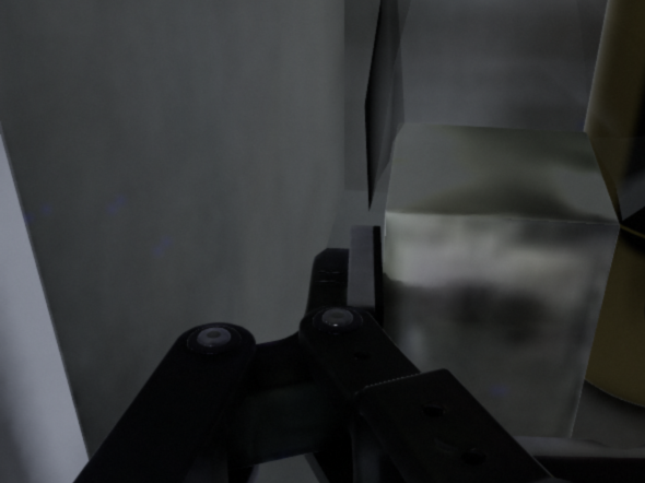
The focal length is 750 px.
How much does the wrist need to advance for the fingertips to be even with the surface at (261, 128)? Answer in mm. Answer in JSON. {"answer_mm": 45}
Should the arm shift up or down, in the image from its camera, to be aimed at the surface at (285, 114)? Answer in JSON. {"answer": "up"}
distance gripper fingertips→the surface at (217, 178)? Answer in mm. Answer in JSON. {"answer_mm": 67}
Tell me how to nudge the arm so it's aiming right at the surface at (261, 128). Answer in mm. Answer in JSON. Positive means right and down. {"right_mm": -60, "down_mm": -17}
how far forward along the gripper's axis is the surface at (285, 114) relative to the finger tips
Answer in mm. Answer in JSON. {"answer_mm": 74}
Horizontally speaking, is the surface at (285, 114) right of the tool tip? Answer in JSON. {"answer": false}
